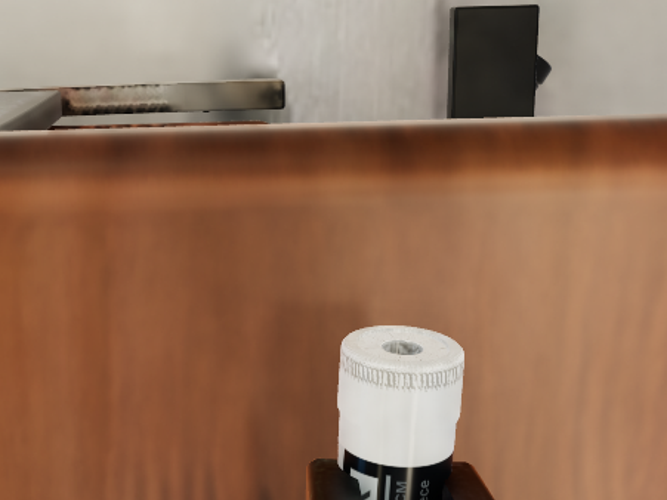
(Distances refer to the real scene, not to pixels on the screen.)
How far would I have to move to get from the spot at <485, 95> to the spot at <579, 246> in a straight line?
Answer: about 743 mm
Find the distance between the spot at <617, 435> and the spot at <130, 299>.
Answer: about 96 mm
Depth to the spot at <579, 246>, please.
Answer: about 198 mm
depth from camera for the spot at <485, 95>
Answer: about 924 mm
